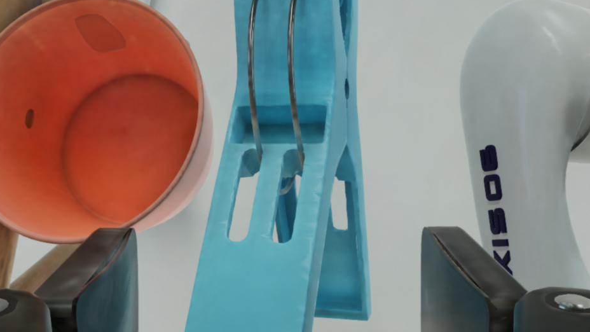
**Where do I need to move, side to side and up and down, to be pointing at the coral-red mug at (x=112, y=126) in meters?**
0.05 left / 0.02 up

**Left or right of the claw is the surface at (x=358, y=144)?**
right

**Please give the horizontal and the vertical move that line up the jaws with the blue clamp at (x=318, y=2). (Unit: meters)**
0.01 right / 0.05 up

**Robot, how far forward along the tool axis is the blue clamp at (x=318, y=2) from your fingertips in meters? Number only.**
0.03

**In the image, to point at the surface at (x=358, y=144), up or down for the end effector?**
up

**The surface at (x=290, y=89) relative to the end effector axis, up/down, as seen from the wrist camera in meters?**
0.03 up

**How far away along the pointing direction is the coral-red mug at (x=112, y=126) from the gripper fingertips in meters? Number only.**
0.08

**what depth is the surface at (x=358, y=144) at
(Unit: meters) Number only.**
0.17

